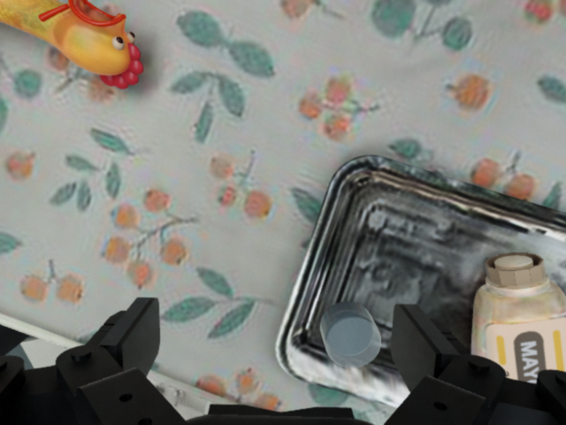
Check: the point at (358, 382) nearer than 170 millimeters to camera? No.
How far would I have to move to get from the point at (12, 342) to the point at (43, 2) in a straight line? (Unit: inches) Roughly 18.5 inches.
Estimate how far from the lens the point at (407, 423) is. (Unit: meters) Roughly 0.076 meters.
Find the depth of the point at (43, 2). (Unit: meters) Roughly 0.245 meters.
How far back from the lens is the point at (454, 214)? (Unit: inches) Roughly 12.7 inches.
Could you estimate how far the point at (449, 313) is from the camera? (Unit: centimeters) Roughly 33.5 centimeters.
